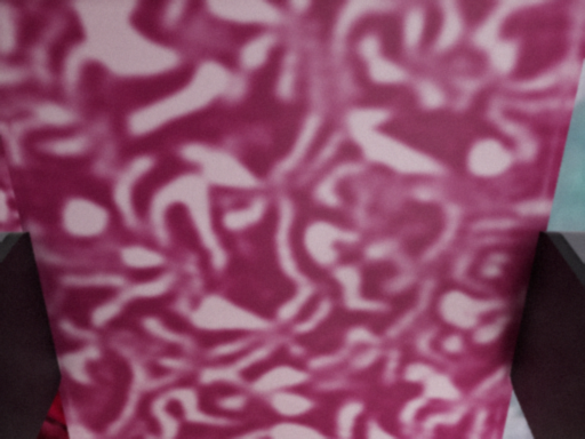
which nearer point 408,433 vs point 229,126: point 229,126
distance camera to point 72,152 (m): 0.07
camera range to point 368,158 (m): 0.07
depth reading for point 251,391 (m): 0.08
